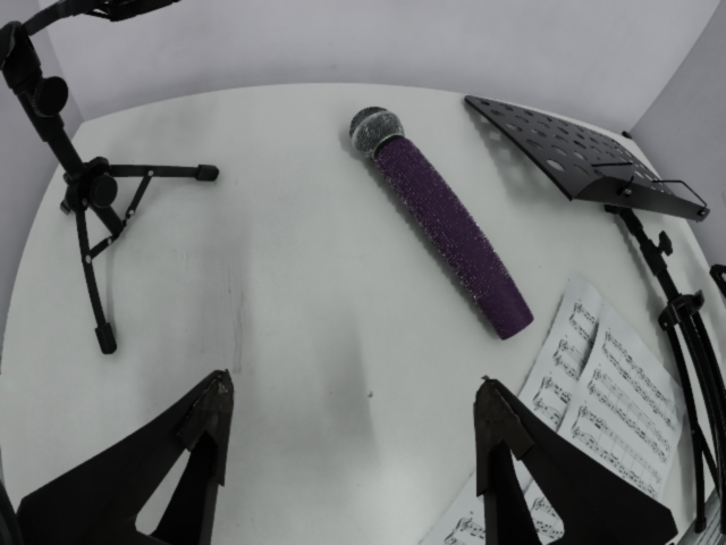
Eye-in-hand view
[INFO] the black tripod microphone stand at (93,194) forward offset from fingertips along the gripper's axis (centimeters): 8.7
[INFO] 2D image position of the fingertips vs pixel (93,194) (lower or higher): lower
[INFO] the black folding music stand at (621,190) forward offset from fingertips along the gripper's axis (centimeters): 15.5
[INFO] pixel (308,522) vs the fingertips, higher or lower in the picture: lower
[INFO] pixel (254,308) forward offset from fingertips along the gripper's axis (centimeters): 10.2
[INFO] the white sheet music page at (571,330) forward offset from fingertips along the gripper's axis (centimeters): 11.0
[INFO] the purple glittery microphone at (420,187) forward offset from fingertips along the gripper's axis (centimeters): 17.2
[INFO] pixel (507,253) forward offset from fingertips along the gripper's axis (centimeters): 17.3
